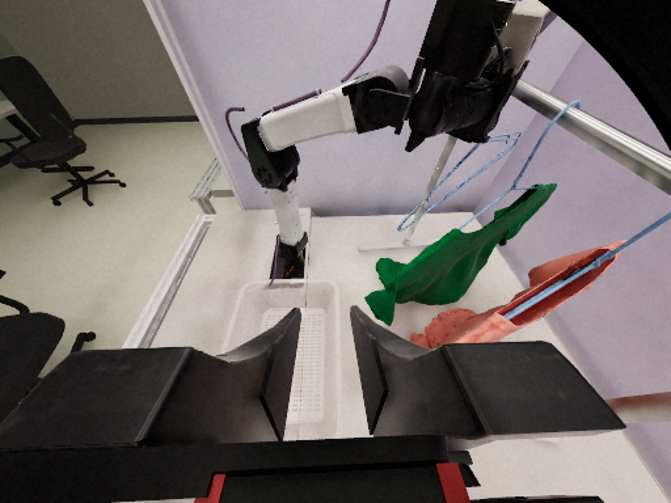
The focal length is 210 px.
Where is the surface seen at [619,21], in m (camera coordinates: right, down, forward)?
(0.013, -0.010, 0.009)

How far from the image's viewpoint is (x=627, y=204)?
1.485 feet

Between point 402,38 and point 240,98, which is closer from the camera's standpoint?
point 402,38

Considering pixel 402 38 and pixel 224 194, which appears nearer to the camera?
pixel 402 38

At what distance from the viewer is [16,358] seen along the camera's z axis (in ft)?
2.690

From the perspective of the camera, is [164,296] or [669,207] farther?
[164,296]

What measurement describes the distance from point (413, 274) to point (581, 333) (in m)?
0.586

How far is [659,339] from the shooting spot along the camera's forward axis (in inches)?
16.31

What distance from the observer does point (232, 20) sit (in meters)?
0.487

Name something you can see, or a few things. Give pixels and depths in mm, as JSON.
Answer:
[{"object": "plastic basket", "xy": [325, 426], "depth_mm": 422}, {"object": "blue hanger", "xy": [607, 256], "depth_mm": 209}]

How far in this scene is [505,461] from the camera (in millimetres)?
427

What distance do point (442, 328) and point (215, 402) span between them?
0.672 meters

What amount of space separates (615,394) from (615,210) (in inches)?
17.04

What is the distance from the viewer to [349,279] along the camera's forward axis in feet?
2.315

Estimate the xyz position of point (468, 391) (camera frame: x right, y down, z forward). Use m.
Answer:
(0.020, 0.021, 0.031)

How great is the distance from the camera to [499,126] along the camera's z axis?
0.671 m

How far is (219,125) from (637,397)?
96.7 centimetres

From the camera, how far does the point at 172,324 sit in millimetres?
602
